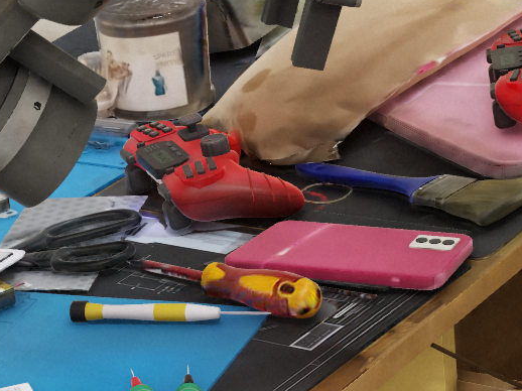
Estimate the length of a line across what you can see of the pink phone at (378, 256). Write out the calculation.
True span ≈ 16.2 cm
Edge pixels: (241, 245), (461, 263)
Apparent span = √((461 - 241)² + (263 - 245)²) = 221 px
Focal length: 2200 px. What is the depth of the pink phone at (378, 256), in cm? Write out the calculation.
Distance = focal length × true span / apparent span = 2200 × 16.2 / 221 = 161.3 cm
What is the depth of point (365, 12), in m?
1.91
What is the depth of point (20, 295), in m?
1.55
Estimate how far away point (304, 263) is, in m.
1.54
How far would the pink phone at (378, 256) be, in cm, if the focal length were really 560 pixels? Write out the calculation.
Distance = focal length × true span / apparent span = 560 × 16.2 / 221 = 41.0 cm
